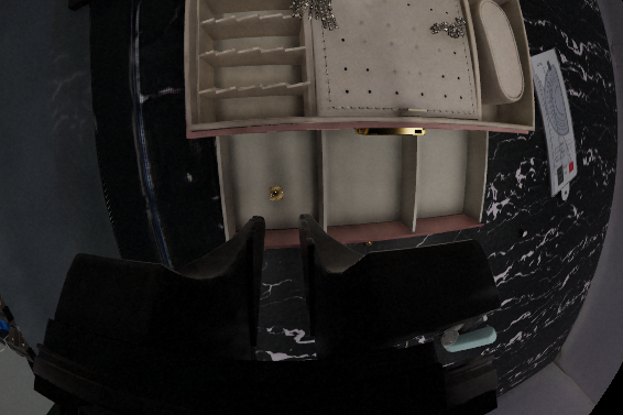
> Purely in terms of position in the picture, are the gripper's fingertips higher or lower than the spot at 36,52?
The gripper's fingertips are lower in the picture.
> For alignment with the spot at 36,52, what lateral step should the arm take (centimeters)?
From here, 28.9 centimeters left.
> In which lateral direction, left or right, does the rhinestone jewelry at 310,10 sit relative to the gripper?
Should be right.
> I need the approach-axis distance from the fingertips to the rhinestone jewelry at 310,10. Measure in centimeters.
The rhinestone jewelry at 310,10: 6.4 centimeters.
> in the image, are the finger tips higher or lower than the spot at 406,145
In the image, the finger tips appear lower than the spot at 406,145.
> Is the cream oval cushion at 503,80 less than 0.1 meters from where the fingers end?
no
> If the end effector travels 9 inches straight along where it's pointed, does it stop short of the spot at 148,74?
no
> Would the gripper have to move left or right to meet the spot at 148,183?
I'd say left.
